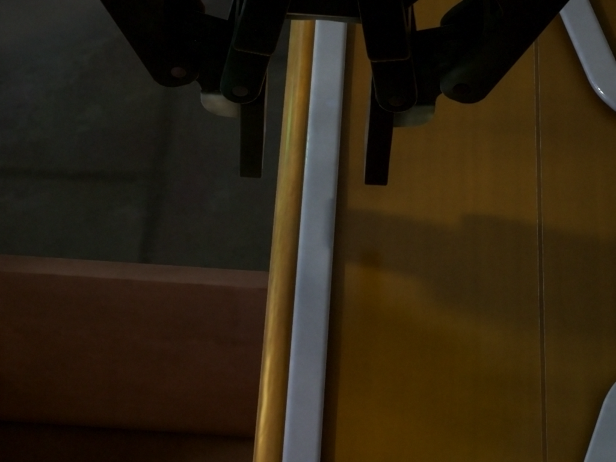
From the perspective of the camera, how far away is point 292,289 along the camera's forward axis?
24.03 inches

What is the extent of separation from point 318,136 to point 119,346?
0.440 m

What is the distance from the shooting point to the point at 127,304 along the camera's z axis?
1.028 meters

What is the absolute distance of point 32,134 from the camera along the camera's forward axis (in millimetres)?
1796

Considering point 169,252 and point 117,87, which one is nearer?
point 169,252

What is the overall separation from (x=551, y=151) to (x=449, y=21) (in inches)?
3.75

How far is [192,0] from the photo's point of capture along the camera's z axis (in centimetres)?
56.5

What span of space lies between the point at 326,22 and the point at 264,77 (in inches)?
4.88

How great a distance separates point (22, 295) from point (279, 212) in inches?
16.55

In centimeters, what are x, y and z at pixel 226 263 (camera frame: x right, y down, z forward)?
(-7.2, 2.9, 170.6)

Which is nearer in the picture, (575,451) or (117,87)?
(575,451)

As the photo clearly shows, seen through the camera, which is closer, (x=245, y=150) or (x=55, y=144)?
(x=245, y=150)

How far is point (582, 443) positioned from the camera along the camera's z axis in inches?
22.69

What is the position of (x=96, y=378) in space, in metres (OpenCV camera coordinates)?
(-0.118, 0.083, 1.087)

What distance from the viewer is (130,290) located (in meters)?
1.018

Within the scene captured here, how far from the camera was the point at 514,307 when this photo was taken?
0.606m

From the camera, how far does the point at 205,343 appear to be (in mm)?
1052

